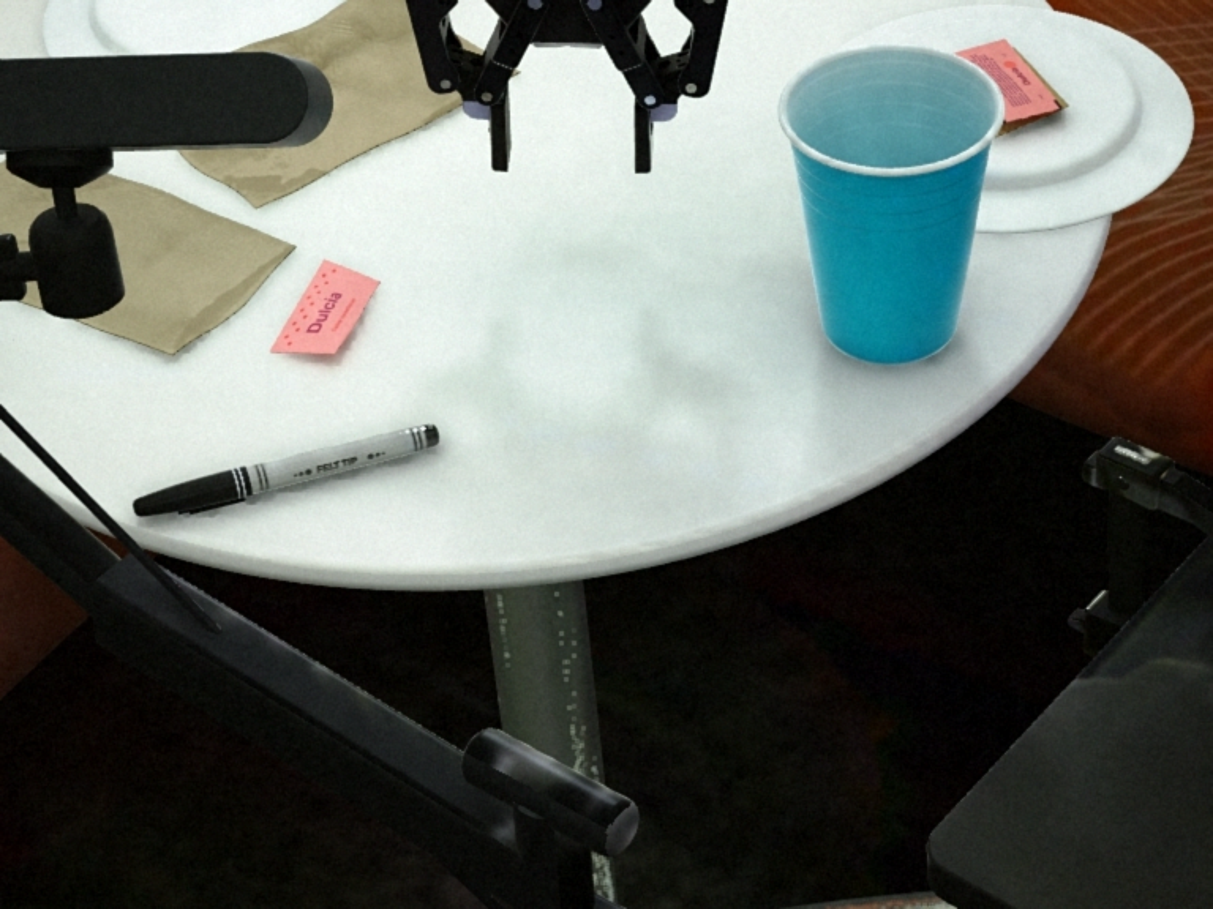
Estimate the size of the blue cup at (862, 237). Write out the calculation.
True size ~ 13.7 cm
Edges: (837, 348), (906, 44)
Size in pixels = sqrt((906 - 837)**2 + (348 - 44)**2) = 312 px
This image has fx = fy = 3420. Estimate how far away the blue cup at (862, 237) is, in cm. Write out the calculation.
Depth = focal length * true size / size in pixels = 3420 * 13.7 / 312 = 150.2 cm
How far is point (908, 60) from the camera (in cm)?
149.3
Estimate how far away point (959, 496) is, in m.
2.513
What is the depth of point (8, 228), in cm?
161.3
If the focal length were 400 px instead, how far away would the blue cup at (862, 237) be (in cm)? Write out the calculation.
Depth = focal length * true size / size in pixels = 400 * 13.7 / 312 = 17.6 cm
